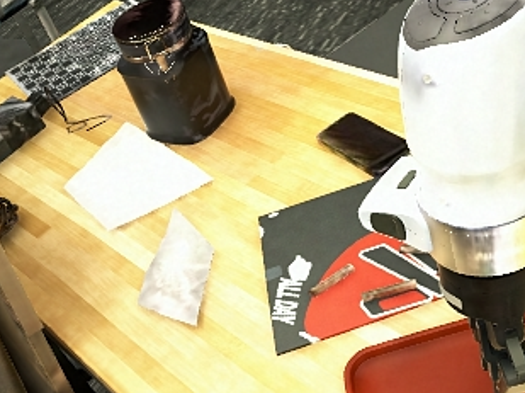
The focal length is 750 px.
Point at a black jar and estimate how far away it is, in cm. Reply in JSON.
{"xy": [153, 38], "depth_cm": 100.5}
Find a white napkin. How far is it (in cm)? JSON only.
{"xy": [133, 157], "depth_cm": 112.8}
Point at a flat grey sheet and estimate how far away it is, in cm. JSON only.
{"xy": [180, 261], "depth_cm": 93.8}
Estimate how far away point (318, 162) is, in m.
1.00
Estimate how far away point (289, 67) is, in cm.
117.9
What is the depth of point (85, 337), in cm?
90.3
